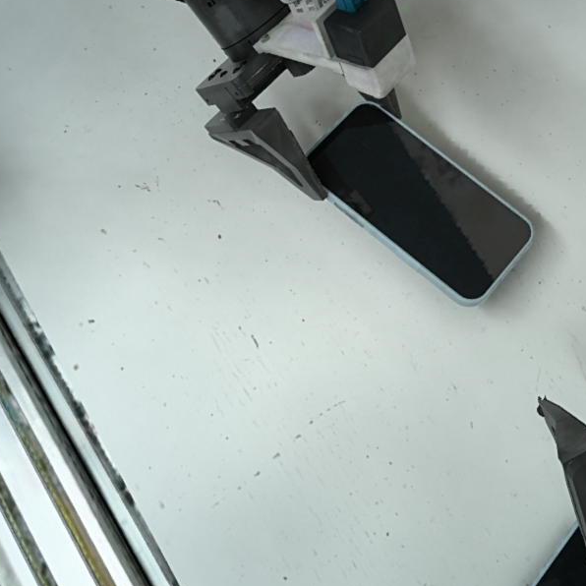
(1) How far is pixel (102, 316) from me, looking through this camera? Roughly is fine.
Solution: About 0.61m.
(2) Depth to the smartphone at (459, 229), please. Roughly is fine.
Solution: Roughly 0.55m from the viewpoint.
(3) Looking at this photo, what's the depth of the phone case at (440, 284)? Roughly is fine.
Solution: Around 0.54m.
(4) Let me know the depth of pixel (310, 292). Roughly is fine.
Solution: 0.59m, roughly.
(5) I'd like the distance from the camera to pixel (372, 425). Roughly is fine.
Solution: Somewhere near 0.55m.
